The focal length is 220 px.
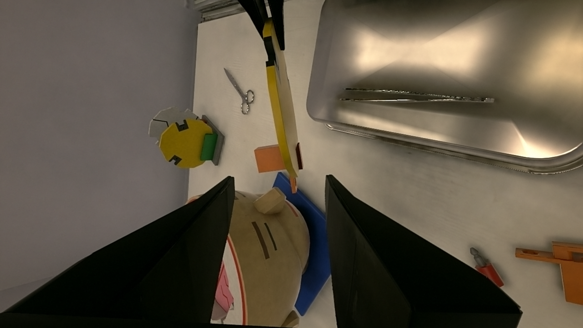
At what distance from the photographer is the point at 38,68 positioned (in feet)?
1.54

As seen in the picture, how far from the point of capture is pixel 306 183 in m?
0.34

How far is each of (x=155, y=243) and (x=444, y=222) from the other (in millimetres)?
241

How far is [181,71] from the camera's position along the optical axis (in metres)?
0.64

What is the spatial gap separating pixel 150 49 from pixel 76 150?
12.23 inches

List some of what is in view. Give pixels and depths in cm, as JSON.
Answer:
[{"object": "yellow disc", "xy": [191, 146], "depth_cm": 50.3}, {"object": "silver straight scissors", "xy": [233, 81], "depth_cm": 46.9}, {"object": "rack", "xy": [214, 139], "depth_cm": 52.4}, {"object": "metal utensil", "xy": [485, 100], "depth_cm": 14.8}]

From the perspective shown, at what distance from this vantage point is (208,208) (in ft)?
0.28

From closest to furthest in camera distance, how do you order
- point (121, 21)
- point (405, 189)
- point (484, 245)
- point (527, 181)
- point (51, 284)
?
point (51, 284) < point (527, 181) < point (484, 245) < point (405, 189) < point (121, 21)

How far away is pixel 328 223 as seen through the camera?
0.355ft

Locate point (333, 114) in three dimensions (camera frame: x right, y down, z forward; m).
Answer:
(0.046, -0.054, 0.246)

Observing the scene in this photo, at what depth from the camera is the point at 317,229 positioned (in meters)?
0.32

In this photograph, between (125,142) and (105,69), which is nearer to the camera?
(105,69)

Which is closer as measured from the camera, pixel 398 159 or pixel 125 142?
pixel 398 159

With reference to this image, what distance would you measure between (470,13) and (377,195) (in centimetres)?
17.7

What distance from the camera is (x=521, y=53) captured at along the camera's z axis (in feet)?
0.46

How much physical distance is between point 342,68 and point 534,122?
0.505ft

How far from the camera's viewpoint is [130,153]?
63.0 cm

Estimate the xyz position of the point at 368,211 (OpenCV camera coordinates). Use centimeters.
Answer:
(2.7, 1.7, 8.0)
